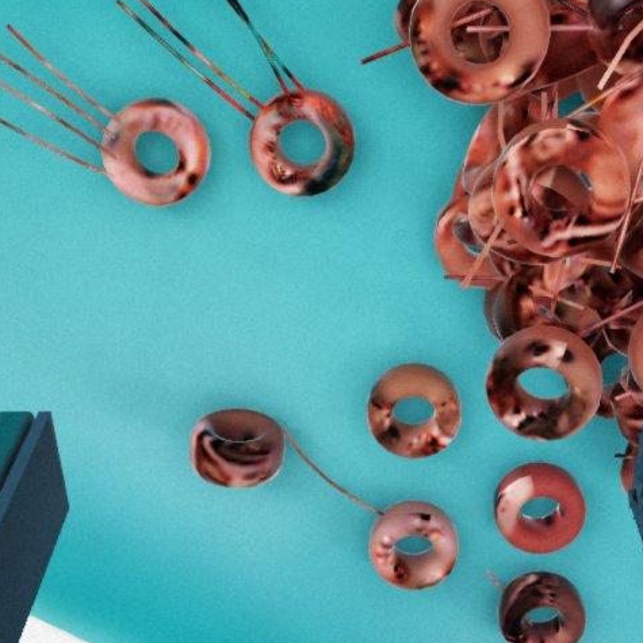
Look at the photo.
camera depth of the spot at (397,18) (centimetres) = 21.5
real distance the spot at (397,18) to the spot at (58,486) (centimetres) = 11.7
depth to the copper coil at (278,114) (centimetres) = 25.3
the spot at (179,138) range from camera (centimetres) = 25.7
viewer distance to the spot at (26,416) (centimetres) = 16.5
